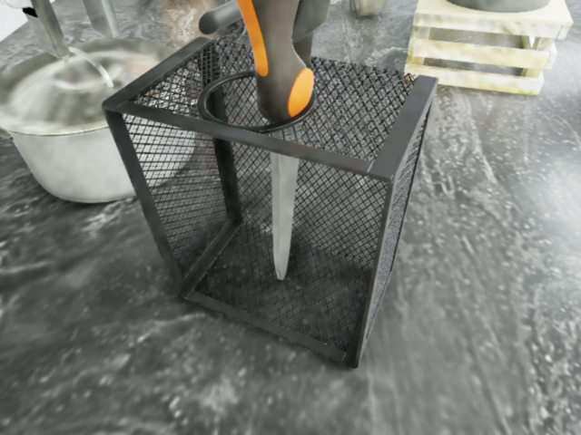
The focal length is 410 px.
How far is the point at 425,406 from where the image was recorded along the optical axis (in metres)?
0.169

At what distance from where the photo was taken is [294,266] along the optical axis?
0.727ft

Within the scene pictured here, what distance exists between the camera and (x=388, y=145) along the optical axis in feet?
0.370

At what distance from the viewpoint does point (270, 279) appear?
0.710ft

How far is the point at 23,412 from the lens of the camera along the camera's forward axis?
0.172 m

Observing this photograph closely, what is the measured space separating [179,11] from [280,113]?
455 mm

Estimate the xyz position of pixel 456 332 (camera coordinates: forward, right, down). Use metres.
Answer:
(0.192, 0.077, 0.054)

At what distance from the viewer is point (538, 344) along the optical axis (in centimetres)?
18.7

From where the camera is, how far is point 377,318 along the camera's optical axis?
0.651 feet

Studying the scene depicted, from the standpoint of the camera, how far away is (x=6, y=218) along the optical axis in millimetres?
254

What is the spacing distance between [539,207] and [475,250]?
0.059 metres

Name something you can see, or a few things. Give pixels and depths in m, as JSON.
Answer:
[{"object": "slatted stand", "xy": [540, 24], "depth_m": 0.303}]

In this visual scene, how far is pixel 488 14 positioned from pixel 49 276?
344 mm

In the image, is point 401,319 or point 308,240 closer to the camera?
point 401,319

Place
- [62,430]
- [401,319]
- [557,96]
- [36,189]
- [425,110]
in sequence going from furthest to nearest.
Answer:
1. [557,96]
2. [36,189]
3. [401,319]
4. [62,430]
5. [425,110]

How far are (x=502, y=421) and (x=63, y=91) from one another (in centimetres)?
27.6

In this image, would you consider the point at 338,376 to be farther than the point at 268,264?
No

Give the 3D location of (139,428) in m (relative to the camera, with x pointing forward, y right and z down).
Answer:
(0.166, -0.061, 0.085)
